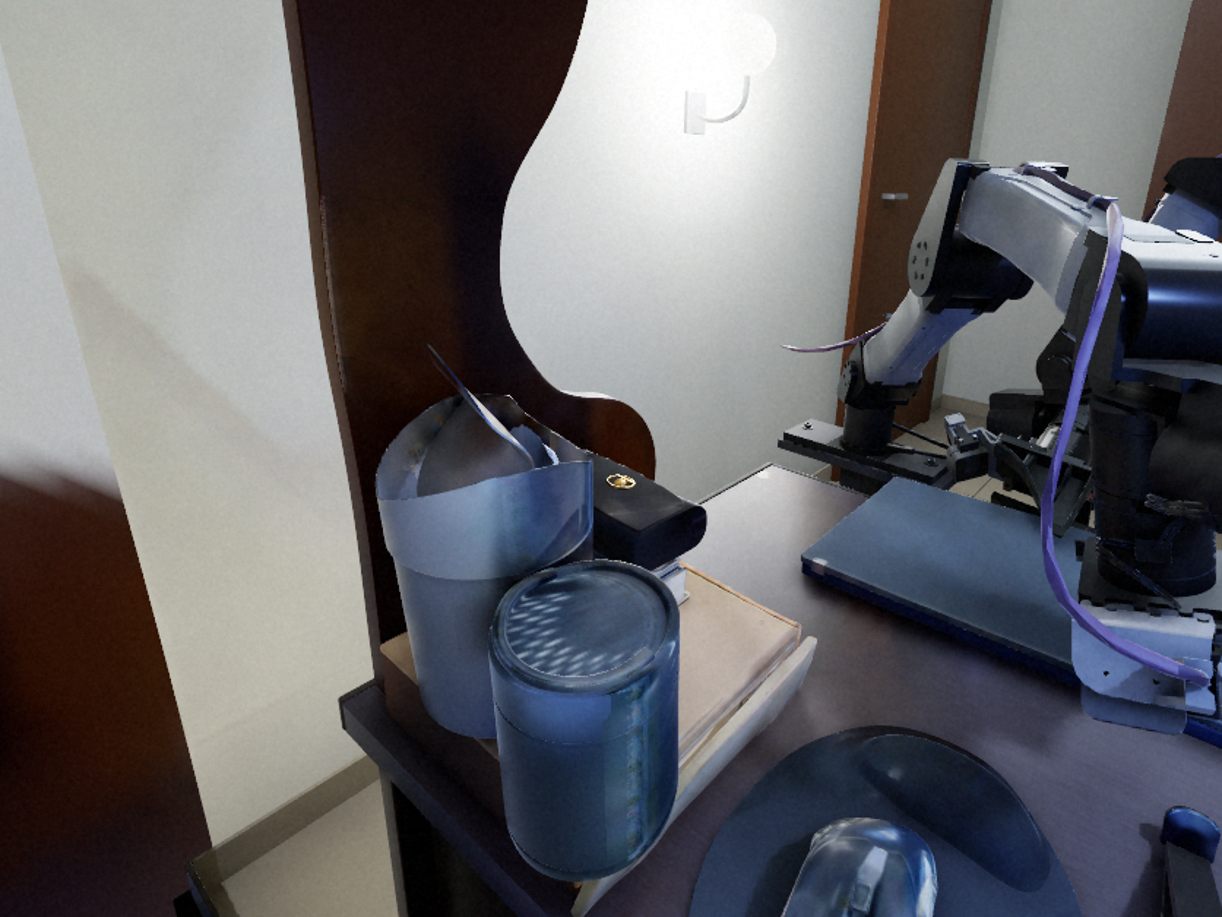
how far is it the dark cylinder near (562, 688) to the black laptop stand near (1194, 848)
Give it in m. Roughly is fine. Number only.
0.37
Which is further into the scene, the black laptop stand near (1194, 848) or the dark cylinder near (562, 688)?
black laptop stand
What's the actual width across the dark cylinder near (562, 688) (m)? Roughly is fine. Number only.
0.08
